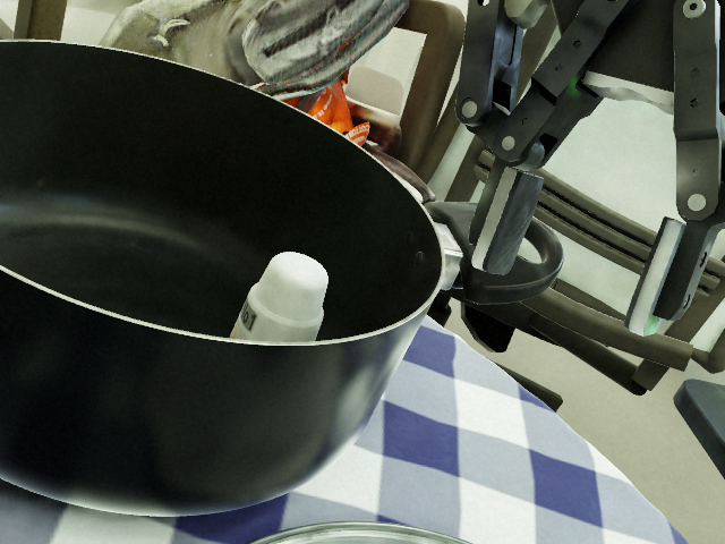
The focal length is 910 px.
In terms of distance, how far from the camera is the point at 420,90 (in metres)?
1.154

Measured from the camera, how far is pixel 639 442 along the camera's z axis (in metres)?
2.004

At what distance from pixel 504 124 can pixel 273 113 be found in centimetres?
22.0

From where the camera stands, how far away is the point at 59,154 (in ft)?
1.614

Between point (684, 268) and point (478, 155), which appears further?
point (478, 155)

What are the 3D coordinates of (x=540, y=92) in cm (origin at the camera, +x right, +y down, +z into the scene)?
(5.9, -5.9, 30.1)

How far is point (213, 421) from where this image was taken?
0.318 m

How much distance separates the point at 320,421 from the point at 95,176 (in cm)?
23.7

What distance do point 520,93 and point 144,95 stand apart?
0.671 metres

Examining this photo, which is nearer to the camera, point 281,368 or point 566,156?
point 281,368

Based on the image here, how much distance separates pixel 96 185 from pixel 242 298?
4.11 inches

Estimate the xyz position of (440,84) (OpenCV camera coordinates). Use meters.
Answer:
(0.098, -0.236, 1.143)

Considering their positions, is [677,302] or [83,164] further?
[83,164]

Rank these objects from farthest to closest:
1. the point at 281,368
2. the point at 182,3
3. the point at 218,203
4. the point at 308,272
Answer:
1. the point at 182,3
2. the point at 218,203
3. the point at 308,272
4. the point at 281,368

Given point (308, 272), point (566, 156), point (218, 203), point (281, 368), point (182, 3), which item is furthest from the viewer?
point (566, 156)

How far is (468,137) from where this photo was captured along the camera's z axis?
3.831ft

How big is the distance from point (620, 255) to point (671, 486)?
3.268ft

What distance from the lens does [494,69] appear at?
0.315 m

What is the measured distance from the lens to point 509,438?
0.500 meters

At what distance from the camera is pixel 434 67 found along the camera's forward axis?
1.134m

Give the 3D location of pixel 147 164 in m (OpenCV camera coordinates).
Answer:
(-0.122, -0.061, 0.517)

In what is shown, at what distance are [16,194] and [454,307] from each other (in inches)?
70.16

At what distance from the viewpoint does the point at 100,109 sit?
19.29 inches
